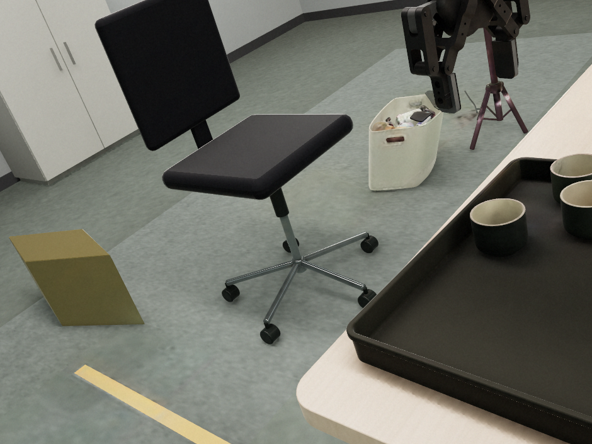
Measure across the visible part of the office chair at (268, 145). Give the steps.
Actual span: about 52.8 cm
Edge pixels: (176, 189), (335, 114)
Span in pixels = sqrt((335 - 176)^2 + (189 - 114)^2) = 176 px
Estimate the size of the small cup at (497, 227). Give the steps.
Actual span: about 5.6 cm
Edge pixels: (472, 231), (527, 223)
Span in pixels = sqrt((527 - 472)^2 + (231 - 223)^2) = 56 px
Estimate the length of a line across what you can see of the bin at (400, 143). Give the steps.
Actual span: about 38.3 cm
Edge pixels: (406, 97), (406, 188)
Span in pixels = 188 - 97 = 91 px
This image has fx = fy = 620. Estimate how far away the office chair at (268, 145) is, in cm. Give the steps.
Distance from the camera = focal length * actual span / span in pixels = 620 * 52.8 / 176 = 186.0 cm
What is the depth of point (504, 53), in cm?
60.7
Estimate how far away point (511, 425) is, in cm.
48.6
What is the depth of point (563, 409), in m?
0.44
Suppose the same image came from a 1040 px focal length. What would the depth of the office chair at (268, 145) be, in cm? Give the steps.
Distance from the camera = focal length * actual span / span in pixels = 1040 * 52.8 / 176 = 312.0 cm
